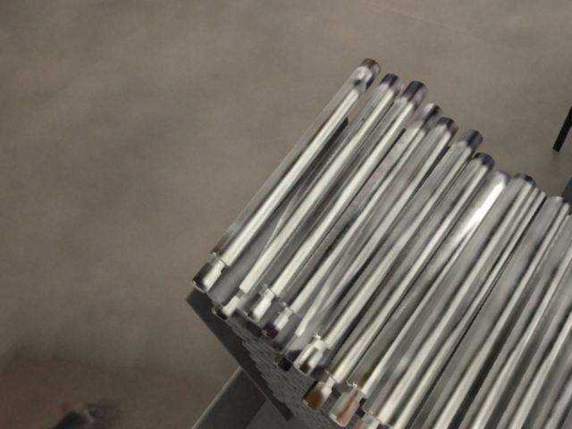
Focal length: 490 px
Would you say the metal rods seen at (293,165) or pixel (120,250) is farther from the camera?
Answer:
Pixel (120,250).
For the log: distance between the shiny rod seen at (363,331) and pixel (323,223)? Answer in metres. A rough figure will do.
Answer:
About 0.06 m.
Is the shiny rod seen at (363,331) out past 0.11 m from the camera?
Answer:
Yes.
Could you estimate how far pixel (335,316) is from the camera? Answer in metres. A rough figure will do.
Answer:
About 0.24 m.
Estimate depth: pixel (323,223). Answer in metres. A rough figure will do.
Answer:
About 0.26 m.
Distance of pixel (226,210) from the lens? Answer in metres. A rough figure will do.
Answer:
About 1.63 m.
